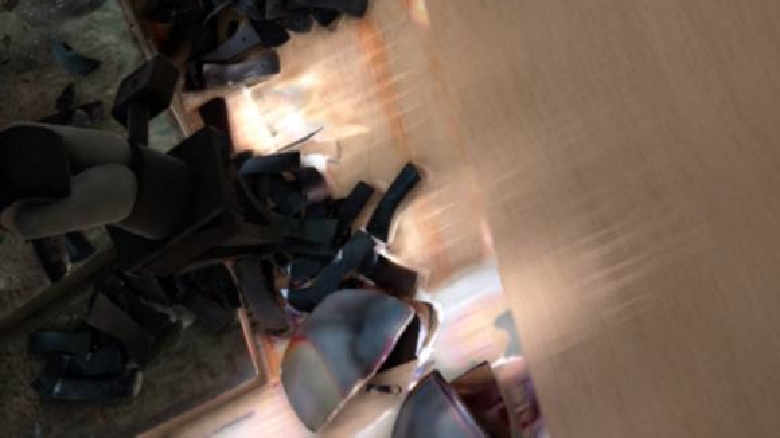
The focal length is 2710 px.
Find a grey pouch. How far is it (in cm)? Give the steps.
Pixel: (339, 335)
Opposite edges: (285, 391), (409, 299)
Apparent size = √((409 − 285)² + (391 − 299)²) = 154 px
Actual size ≈ 10.7 cm
Depth = focal length × actual size / apparent size = 2710 × 10.7 / 154 = 188.3 cm
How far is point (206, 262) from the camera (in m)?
1.841
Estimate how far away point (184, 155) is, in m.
1.817
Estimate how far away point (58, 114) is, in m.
2.014
